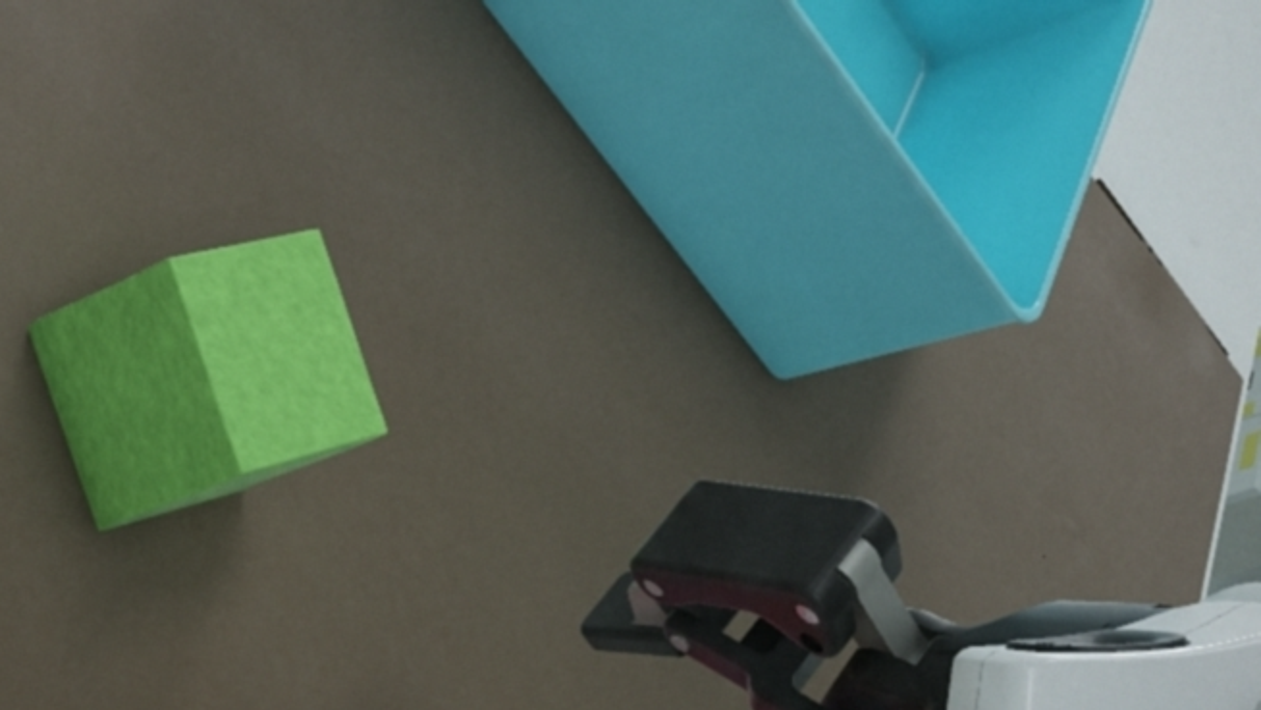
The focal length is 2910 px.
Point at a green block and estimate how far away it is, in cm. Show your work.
Location: (137, 419)
Endpoints: (61, 424), (350, 323)
Apparent size = sqrt((350 - 61)^2 + (424 - 323)^2) = 306 px
Physical size ≈ 8.6 cm
Depth = focal length * physical size / apparent size = 2910 * 8.6 / 306 = 81.8 cm
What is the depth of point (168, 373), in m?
0.788
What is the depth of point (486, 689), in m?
0.924
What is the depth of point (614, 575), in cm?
98.6
